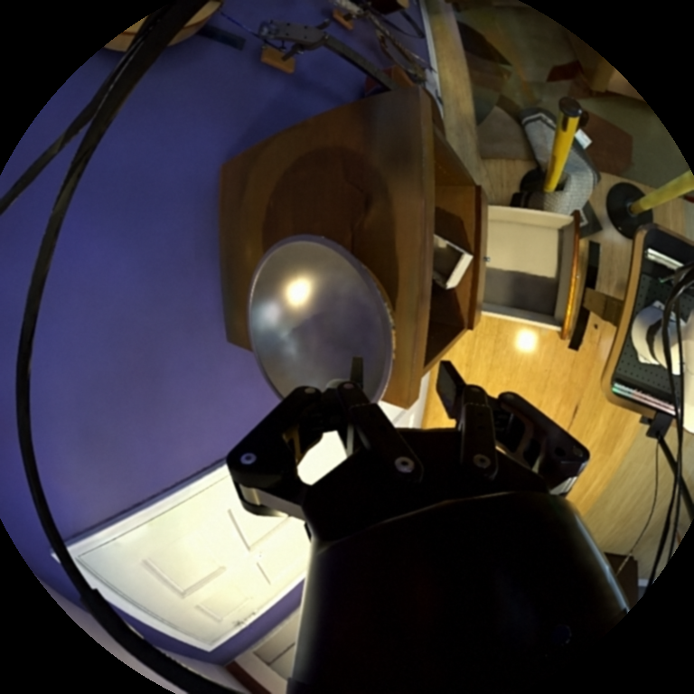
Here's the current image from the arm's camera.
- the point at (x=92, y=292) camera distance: 11.4 inches
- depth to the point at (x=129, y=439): 15.0 inches
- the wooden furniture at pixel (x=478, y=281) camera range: 21.7 inches
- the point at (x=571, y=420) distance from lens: 50.7 inches
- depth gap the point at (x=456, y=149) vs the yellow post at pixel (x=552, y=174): 22.3 inches
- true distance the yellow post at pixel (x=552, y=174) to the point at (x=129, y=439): 63.3 inches
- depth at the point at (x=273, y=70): 15.5 inches
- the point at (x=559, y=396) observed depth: 52.0 inches
